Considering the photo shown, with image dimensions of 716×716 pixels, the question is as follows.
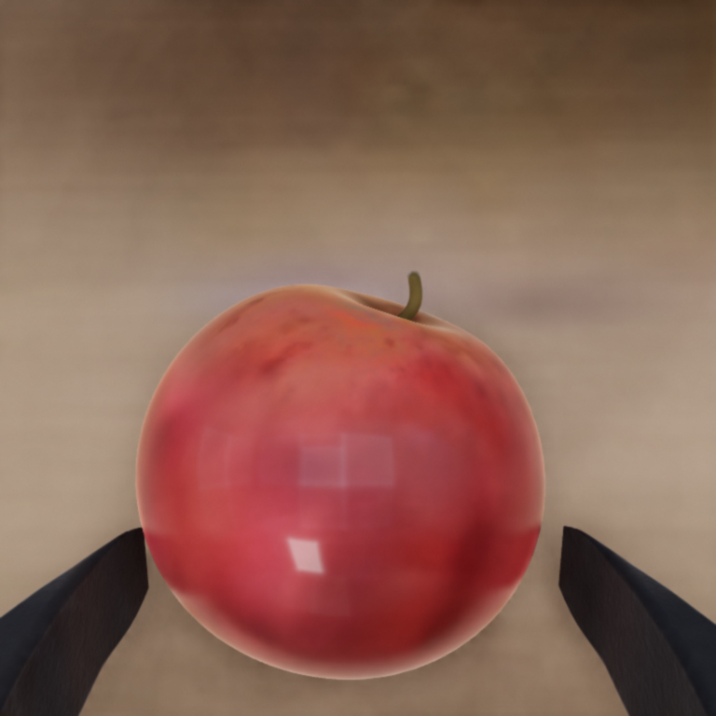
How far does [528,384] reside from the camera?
0.216 metres

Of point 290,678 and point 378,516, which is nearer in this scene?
point 378,516

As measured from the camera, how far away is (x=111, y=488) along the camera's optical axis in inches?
8.36

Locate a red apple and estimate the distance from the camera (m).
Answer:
[288,469], 0.133 m

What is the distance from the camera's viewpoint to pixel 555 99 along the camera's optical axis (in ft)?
0.753

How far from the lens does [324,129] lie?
22.9 cm

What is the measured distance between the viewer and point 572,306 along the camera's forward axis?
0.219m

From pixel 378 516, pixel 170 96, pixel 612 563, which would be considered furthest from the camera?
pixel 170 96

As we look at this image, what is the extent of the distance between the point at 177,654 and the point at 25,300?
96 millimetres

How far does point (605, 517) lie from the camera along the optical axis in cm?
21.0

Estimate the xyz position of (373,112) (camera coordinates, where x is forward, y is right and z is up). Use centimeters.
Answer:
(22.9, 0.4, 6.5)

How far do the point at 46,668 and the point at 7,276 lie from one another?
119 millimetres

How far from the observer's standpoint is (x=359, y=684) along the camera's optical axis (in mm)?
204

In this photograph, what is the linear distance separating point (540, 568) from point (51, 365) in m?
0.131

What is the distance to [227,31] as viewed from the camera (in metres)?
0.234

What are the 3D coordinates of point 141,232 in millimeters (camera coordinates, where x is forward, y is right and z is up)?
(224, -56, 33)

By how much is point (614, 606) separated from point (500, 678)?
5.7 cm

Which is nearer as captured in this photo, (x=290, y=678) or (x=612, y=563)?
(x=612, y=563)
